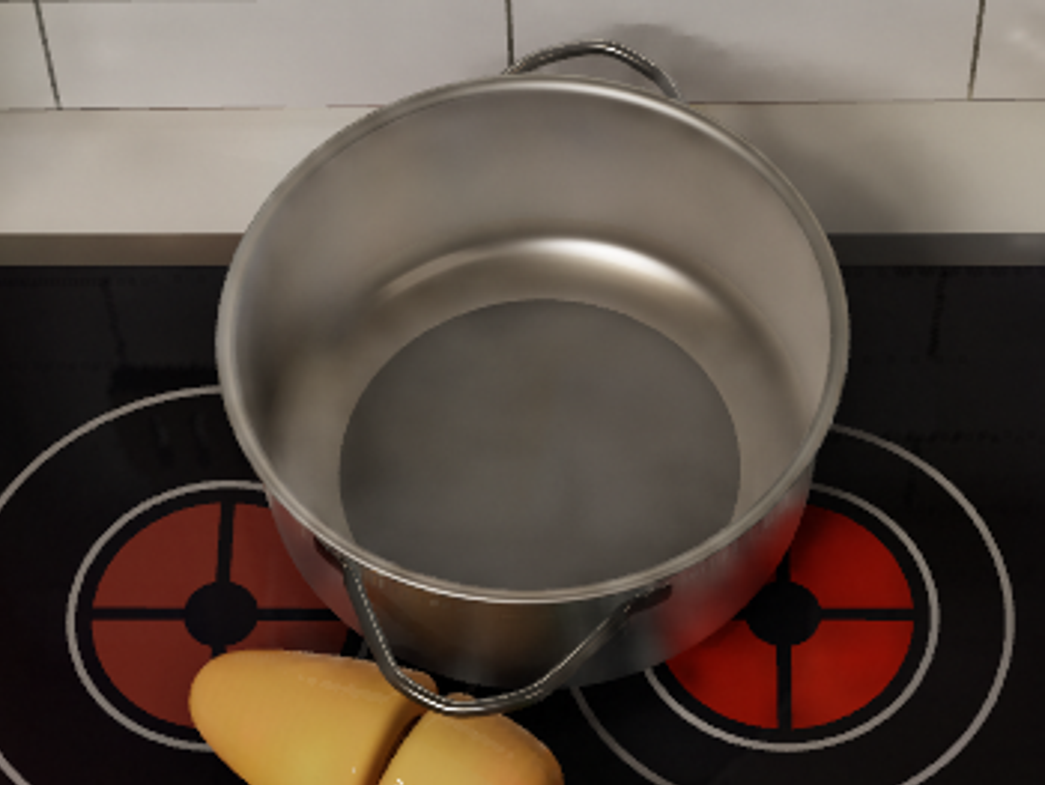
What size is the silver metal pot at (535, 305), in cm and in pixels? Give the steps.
Real span ≈ 12.0 cm
Edge pixels: (267, 498), (830, 247)
Span in pixels = √((830 − 267)² + (498 − 247)²) = 616 px
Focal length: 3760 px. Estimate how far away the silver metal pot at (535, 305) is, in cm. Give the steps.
Depth = focal length × real span / span in pixels = 3760 × 12.0 / 616 = 73.2 cm
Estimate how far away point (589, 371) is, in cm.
77.3
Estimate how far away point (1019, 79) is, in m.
0.80
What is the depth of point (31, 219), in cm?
79.9
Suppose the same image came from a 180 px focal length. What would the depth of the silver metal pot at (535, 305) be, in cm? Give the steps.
Depth = focal length × real span / span in pixels = 180 × 12.0 / 616 = 3.5 cm
